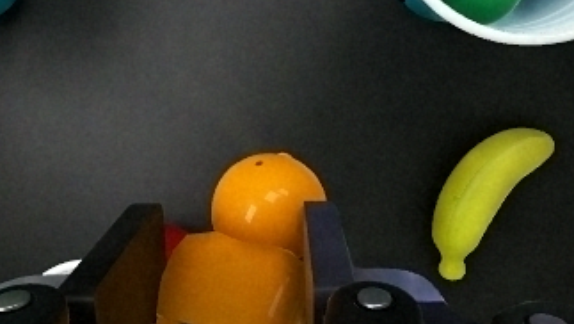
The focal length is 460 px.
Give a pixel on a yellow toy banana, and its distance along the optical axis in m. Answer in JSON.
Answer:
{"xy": [459, 194], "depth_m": 0.244}

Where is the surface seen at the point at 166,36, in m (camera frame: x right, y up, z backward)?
(-0.069, 0.072, -0.266)

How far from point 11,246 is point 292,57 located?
219 mm

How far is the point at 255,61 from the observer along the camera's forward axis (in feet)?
0.87

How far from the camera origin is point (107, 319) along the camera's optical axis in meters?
0.07

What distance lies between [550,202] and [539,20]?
13.8 cm

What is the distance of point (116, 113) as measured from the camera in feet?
0.91

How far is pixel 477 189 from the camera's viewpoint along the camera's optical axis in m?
0.24

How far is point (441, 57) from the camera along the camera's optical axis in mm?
256

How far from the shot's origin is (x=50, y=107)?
0.28m

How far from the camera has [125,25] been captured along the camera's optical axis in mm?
266

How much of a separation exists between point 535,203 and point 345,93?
12.7cm

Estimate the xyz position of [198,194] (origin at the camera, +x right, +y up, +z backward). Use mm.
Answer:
(-54, -20, -284)

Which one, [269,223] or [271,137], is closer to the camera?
[269,223]

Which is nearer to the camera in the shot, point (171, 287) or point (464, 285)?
point (171, 287)

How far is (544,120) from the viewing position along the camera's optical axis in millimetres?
258

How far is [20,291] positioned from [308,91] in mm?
219
